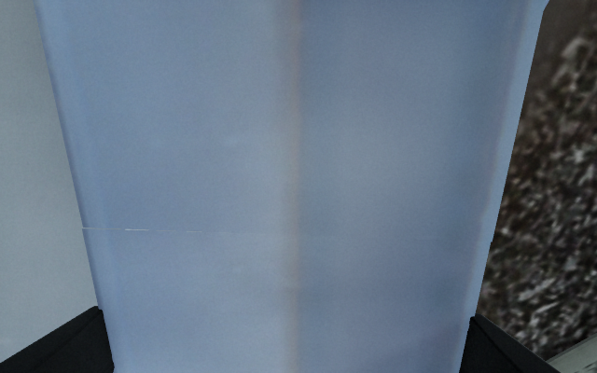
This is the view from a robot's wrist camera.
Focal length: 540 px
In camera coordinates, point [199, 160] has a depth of 92 millimetres.
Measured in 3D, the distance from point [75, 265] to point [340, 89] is 118 millimetres.
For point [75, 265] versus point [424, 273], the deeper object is point [75, 265].
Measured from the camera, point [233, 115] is 88 millimetres away.
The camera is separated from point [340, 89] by 85 millimetres.
